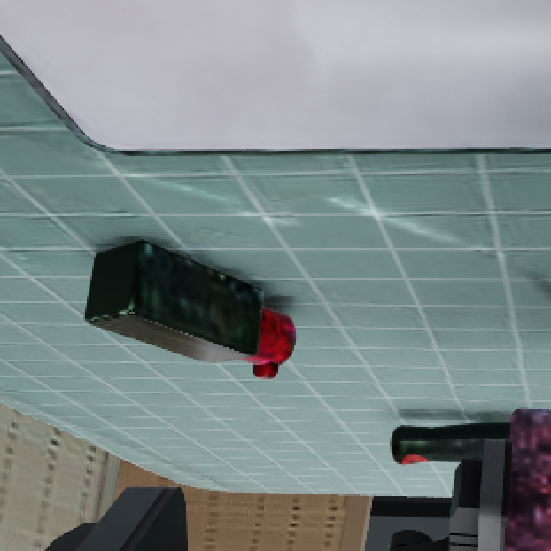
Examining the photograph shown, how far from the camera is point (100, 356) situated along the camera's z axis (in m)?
0.699

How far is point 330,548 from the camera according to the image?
53.73 inches

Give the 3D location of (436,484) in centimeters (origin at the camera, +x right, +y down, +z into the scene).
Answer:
(15.4, 19.9, 104.2)

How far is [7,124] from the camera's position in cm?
40.1

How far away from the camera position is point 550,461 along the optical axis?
0.851 ft

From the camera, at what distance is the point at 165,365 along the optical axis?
0.705 metres

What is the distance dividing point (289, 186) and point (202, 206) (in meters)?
0.045

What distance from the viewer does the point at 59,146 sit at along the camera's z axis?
414 millimetres

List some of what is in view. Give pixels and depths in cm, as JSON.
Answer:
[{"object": "black rectangular container", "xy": [201, 316], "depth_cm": 50.7}]

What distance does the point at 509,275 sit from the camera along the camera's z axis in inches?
19.38

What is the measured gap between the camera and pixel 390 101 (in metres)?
0.344

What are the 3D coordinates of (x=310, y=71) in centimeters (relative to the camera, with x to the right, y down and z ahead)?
(1.1, -6.2, 33.2)
